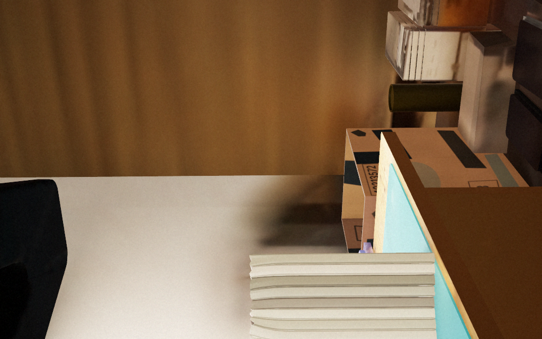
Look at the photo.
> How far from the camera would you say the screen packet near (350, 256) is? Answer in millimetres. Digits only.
527
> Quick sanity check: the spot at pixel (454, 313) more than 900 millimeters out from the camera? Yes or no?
No
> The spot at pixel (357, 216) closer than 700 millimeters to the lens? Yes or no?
No
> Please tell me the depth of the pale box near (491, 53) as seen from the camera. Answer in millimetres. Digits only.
937
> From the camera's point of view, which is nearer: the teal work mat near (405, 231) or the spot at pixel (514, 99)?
teal work mat near (405, 231)
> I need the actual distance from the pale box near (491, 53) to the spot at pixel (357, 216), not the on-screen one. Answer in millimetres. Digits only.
431
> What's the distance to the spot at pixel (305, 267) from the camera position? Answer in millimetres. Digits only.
527
